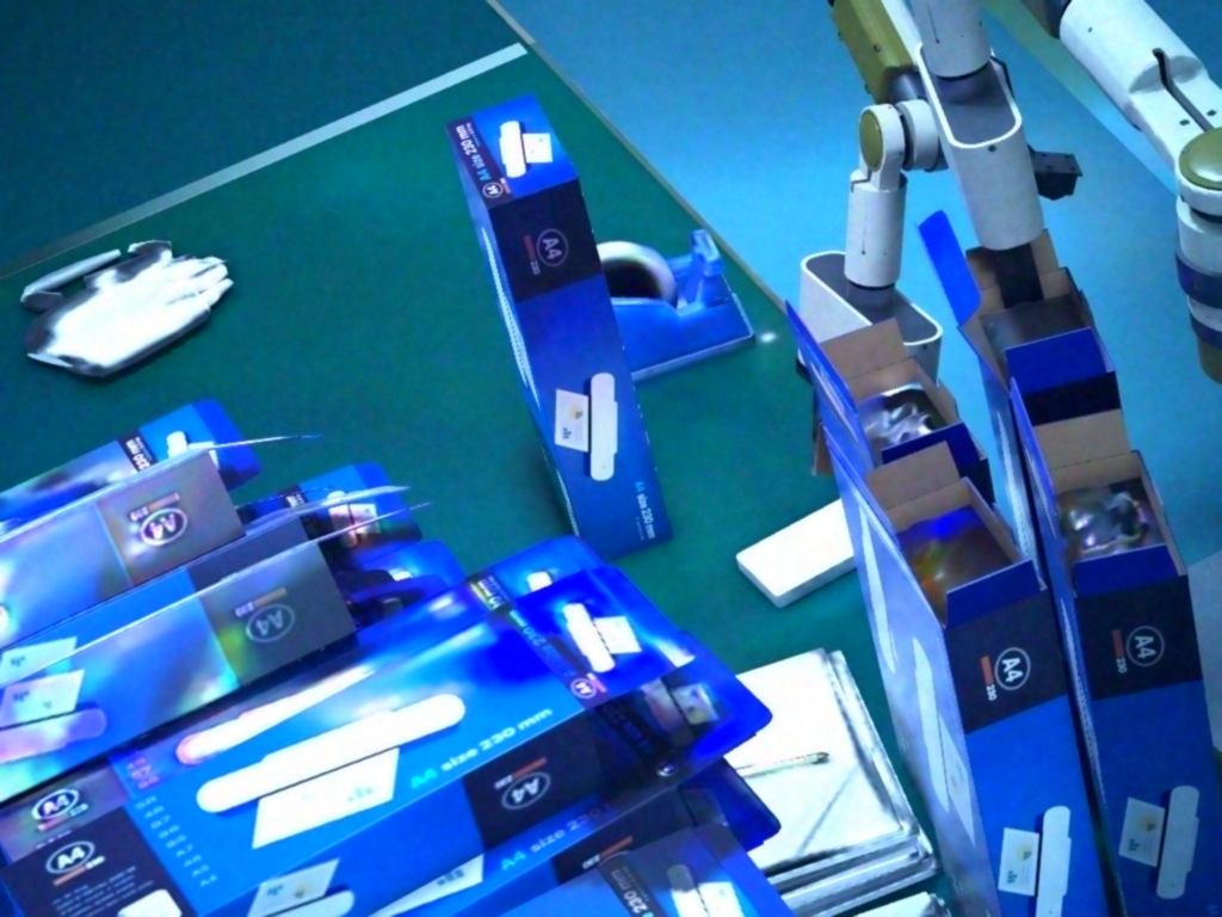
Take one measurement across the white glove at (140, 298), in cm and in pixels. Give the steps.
Physical size ≈ 19.9 cm
Edge pixels: (25, 346), (229, 262)
Size in the image = √((229 - 25)² + (346 - 262)²) = 221 px
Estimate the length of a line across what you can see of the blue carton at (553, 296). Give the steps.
Physical size ≈ 38.1 cm
Edge pixels: (498, 105), (629, 553)
Size in the image = √((629 - 498)² + (553 - 105)²) = 467 px
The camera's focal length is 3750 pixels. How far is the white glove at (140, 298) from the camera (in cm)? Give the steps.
Depth = focal length · physical size / size in the image = 3750 · 19.9 / 221 = 337.7 cm
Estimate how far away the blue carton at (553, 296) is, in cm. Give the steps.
Depth = focal length · physical size / size in the image = 3750 · 38.1 / 467 = 305.9 cm
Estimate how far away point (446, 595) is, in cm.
256.1
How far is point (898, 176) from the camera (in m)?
2.751
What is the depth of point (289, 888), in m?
2.293
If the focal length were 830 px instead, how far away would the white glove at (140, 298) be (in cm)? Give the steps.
Depth = focal length · physical size / size in the image = 830 · 19.9 / 221 = 74.7 cm
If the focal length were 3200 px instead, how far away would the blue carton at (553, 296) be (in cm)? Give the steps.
Depth = focal length · physical size / size in the image = 3200 · 38.1 / 467 = 261.1 cm
